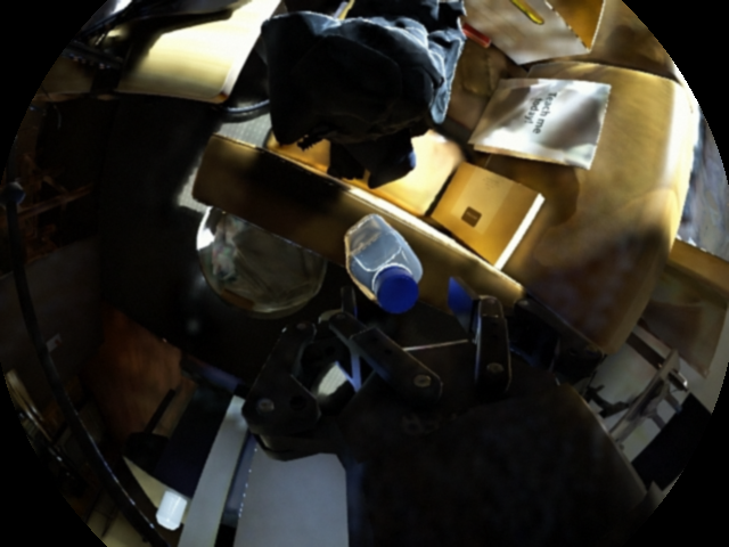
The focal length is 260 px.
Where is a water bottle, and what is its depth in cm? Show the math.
Pixel: (374, 239)
Endpoints: (352, 278), (404, 240)
Size in pixels = sqrt((404 - 352)^2 + (278 - 240)^2) = 64 px
True size ≈ 5.5 cm
Distance from the camera = focal length * true size / size in pixels = 260 * 5.5 / 64 = 22.3 cm
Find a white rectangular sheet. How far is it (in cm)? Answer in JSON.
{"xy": [517, 129], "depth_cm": 41.2}
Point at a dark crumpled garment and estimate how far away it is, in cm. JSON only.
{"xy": [377, 72], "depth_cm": 16.4}
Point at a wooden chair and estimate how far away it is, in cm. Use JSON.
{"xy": [88, 190], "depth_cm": 78.3}
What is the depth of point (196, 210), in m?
0.954
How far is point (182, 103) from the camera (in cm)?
77.0
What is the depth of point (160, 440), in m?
0.962
